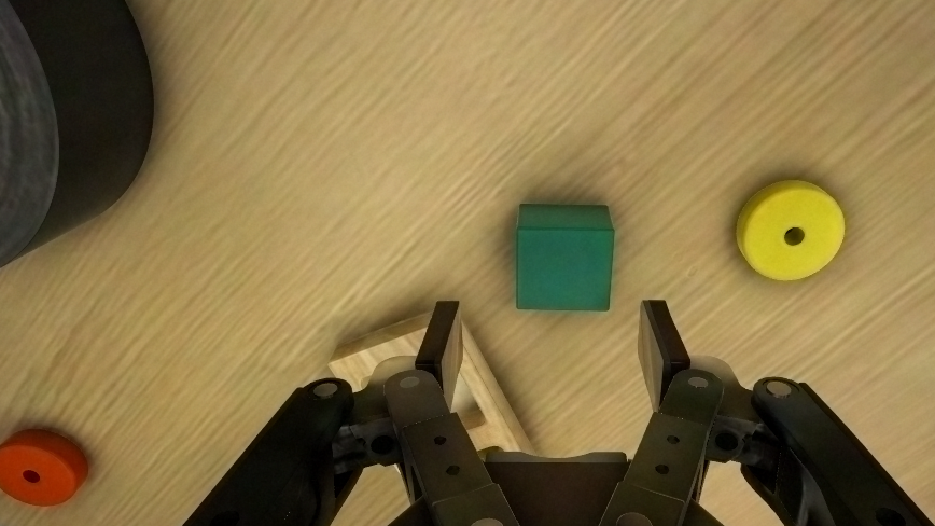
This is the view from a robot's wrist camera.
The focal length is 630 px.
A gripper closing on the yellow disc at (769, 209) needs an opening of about 1.4 in.
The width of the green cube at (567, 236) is 1.3 in.
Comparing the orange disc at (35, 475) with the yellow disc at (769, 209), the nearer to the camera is the yellow disc.
